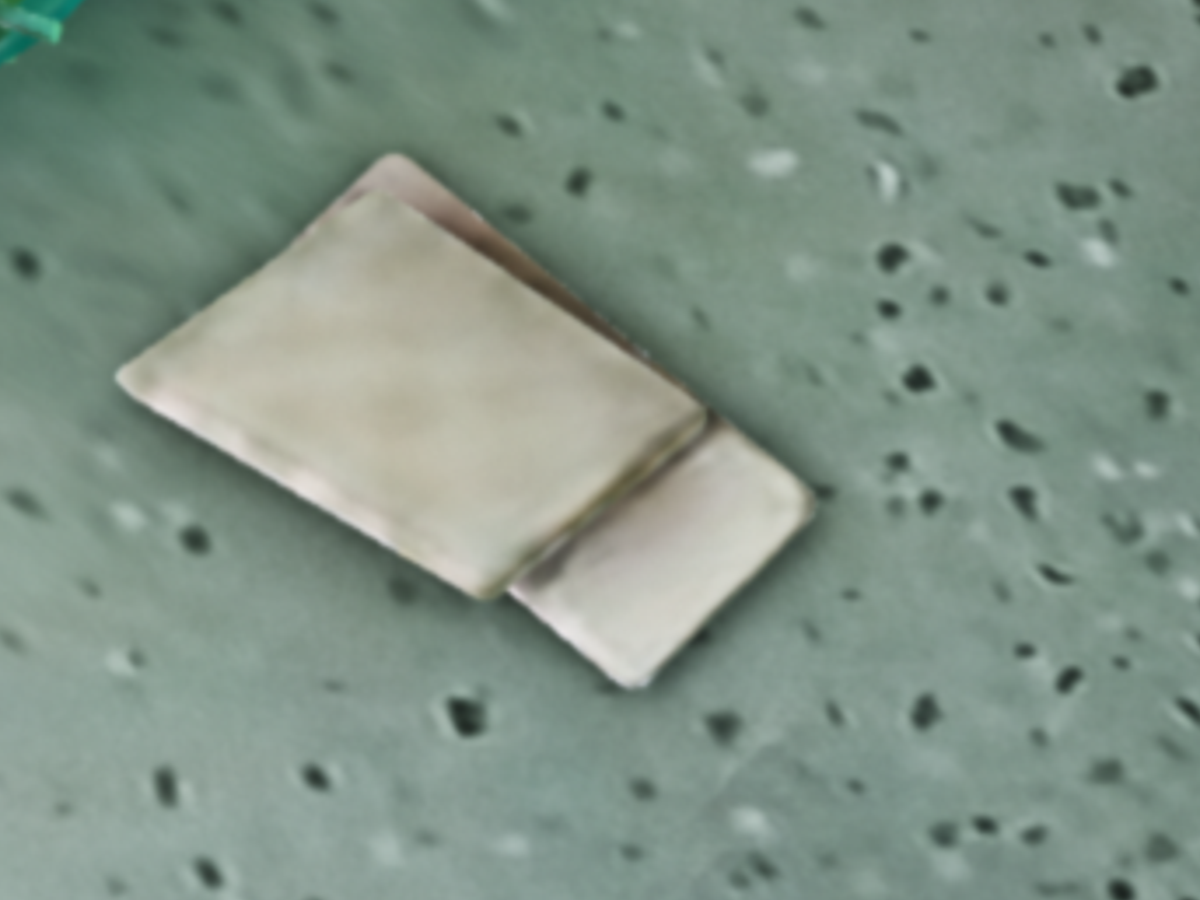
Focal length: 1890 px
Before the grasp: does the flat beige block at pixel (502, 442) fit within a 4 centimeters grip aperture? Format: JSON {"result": false}
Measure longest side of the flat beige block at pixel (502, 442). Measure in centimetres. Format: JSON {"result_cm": 11.9}
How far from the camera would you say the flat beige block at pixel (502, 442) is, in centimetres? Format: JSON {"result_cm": 51.6}
